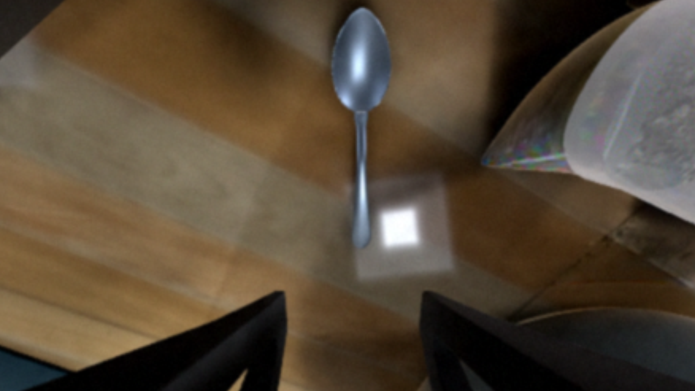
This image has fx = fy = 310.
**Question:** What's the z-distance of the silver metal spoon at column 359, row 85 from the camera? Answer in m.
**Answer:** 0.172 m

**Question:** How far apart are the spot at column 372, row 286 and the silver metal spoon at column 359, row 85 in real space, point to point? Answer in m.
**Answer:** 0.143 m

**Question:** How far back from the lens is the spot at column 614, row 8? Answer in m.
**Answer:** 0.162 m

**Question:** How far is the spot at column 551, row 231 from where the picture was taken? Answer in m.
**Answer:** 0.211 m

**Question:** distance camera the spot at column 470, row 5
Answer in m.
**Answer:** 0.161 m

**Question:** Hey, which is nearer the camera, the spot at column 332, row 38 or the spot at column 372, row 286?
**Answer:** The spot at column 332, row 38

